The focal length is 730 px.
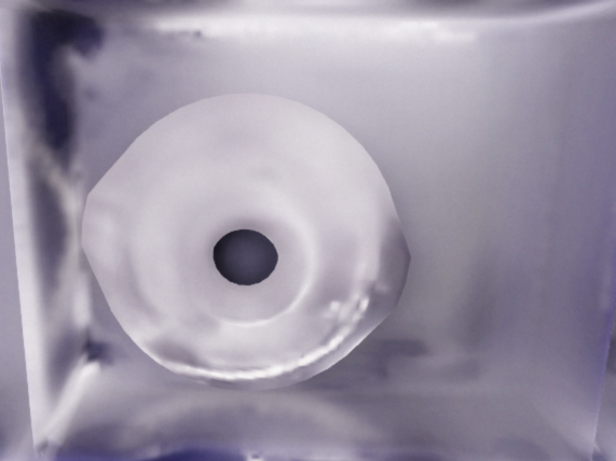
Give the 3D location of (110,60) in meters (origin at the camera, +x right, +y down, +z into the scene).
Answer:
(-0.025, -0.022, 0.093)

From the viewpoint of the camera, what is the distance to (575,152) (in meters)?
0.094

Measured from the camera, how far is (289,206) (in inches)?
3.59

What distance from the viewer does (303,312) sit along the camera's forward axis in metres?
0.095

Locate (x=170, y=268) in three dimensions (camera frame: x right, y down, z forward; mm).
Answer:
(-18, 5, 92)

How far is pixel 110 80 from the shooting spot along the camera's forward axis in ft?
0.308

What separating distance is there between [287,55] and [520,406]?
0.189 feet

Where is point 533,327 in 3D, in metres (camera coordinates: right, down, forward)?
(0.031, 0.014, 0.104)

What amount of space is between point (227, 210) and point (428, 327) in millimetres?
35

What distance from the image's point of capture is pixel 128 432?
0.093 meters

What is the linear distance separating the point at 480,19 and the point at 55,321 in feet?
0.211

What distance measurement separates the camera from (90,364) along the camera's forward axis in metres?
0.102

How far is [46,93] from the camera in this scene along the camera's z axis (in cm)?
8.6

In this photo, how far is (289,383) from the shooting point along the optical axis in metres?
0.101

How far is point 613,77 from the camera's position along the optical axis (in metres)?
0.087
